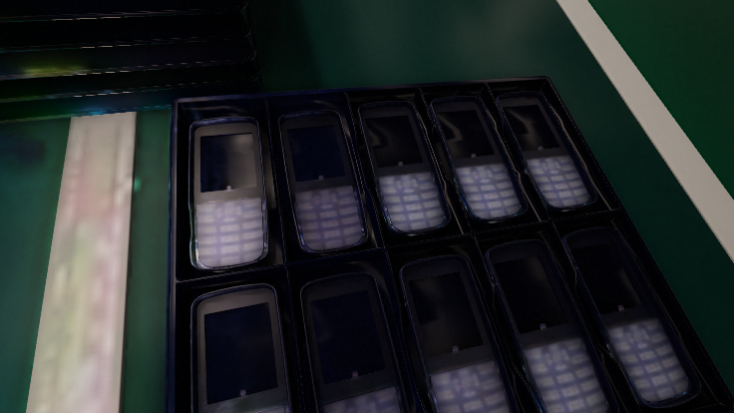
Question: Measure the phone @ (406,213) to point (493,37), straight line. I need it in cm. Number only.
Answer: 24.9

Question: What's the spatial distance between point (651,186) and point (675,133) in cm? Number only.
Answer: 7.9

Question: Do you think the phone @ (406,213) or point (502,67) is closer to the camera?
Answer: phone @ (406,213)

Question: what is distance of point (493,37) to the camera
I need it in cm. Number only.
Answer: 37.8

